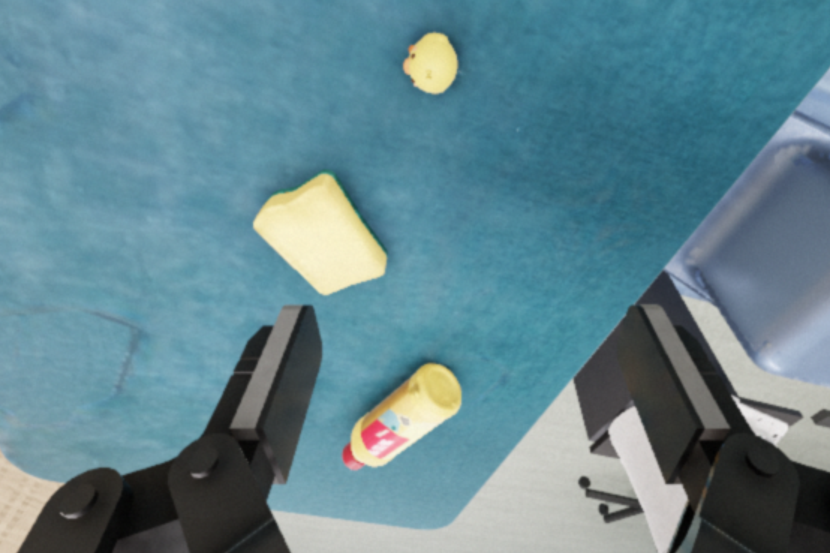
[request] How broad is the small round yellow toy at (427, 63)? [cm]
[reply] Just about 3.1 centimetres.
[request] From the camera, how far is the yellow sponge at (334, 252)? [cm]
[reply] Roughly 36.9 centimetres.
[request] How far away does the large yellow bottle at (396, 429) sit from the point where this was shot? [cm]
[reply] Maybe 48.2 centimetres.
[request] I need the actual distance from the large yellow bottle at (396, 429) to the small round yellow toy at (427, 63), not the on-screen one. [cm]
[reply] About 38.4 centimetres, straight-line.
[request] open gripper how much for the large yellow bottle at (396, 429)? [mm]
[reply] The large yellow bottle at (396, 429): about 57 millimetres.
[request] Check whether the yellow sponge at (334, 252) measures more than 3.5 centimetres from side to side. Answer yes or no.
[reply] yes
